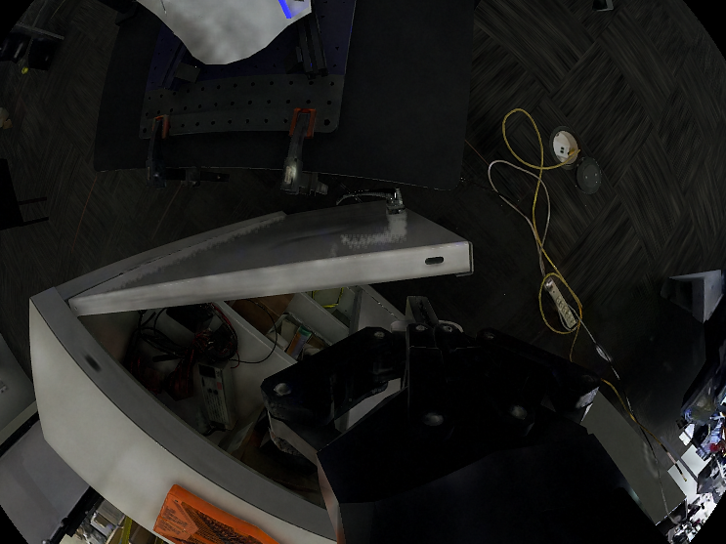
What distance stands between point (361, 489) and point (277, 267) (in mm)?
168

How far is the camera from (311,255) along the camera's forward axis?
219 millimetres

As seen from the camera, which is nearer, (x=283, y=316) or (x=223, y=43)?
(x=223, y=43)

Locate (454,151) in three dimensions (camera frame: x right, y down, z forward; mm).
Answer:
(113, -147, 328)

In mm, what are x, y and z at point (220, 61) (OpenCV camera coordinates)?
(-161, -241, 246)

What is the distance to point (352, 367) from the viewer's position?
3.99 inches

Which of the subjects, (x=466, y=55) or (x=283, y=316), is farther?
(x=283, y=316)

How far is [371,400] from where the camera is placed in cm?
57.5

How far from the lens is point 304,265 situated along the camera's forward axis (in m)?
0.200

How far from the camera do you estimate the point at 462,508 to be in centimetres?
3.2

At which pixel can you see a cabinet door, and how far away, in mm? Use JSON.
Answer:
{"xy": [228, 275], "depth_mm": 204}

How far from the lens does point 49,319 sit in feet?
0.605

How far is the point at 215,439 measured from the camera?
2.080ft

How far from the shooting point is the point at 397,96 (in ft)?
1.021

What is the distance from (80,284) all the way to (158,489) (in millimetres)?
288

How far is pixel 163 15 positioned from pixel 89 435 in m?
0.497

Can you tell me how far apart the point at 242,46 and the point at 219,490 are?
1.560 ft
